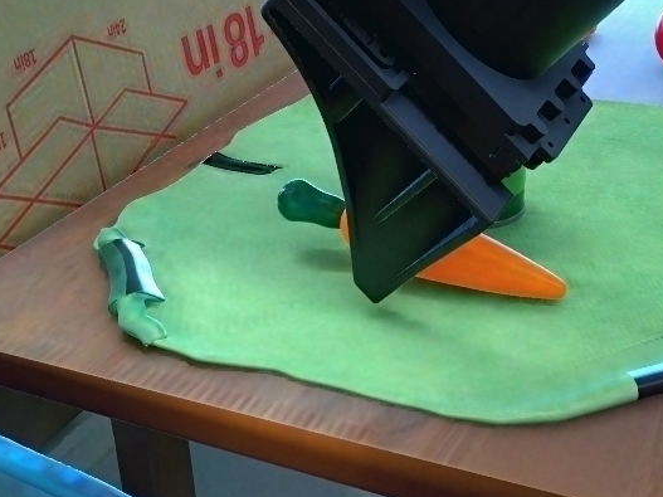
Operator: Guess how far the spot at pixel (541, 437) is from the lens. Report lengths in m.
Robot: Roughly 0.335 meters.
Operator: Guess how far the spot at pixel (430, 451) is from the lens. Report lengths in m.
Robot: Roughly 0.332 meters.
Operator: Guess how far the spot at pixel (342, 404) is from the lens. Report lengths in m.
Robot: Roughly 0.356 meters.
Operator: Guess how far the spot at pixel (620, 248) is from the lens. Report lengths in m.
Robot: Roughly 0.437 meters.
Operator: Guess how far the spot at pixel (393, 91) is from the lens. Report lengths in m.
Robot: Roughly 0.332 meters.
